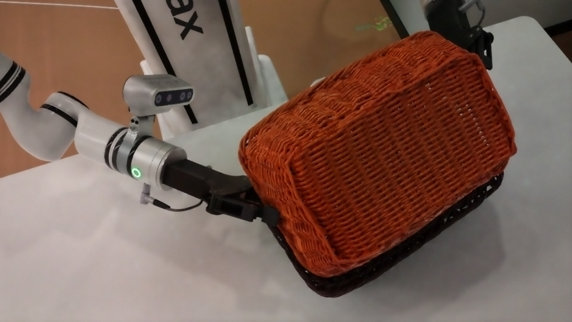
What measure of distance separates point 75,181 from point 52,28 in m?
1.568

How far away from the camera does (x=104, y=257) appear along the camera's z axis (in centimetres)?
70.0

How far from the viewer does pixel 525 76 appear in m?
0.780

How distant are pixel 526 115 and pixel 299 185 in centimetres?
46.8

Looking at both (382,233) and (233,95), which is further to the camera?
(233,95)

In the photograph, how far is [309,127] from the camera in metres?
0.475

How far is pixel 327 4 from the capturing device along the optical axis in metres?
1.951

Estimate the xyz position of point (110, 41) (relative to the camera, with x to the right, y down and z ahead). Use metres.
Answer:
(-0.735, -0.501, 1.977)

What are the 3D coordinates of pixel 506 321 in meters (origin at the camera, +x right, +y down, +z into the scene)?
(0.280, 0.204, 0.599)

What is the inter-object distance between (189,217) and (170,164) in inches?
6.84

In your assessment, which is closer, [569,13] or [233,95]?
[233,95]

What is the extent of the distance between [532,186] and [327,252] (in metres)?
0.384

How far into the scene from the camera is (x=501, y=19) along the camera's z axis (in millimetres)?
1586

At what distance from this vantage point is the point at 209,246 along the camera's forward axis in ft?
2.267

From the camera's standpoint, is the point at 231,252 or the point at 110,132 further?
the point at 231,252

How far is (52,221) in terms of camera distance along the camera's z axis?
73.9 cm

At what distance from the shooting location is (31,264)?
0.707m
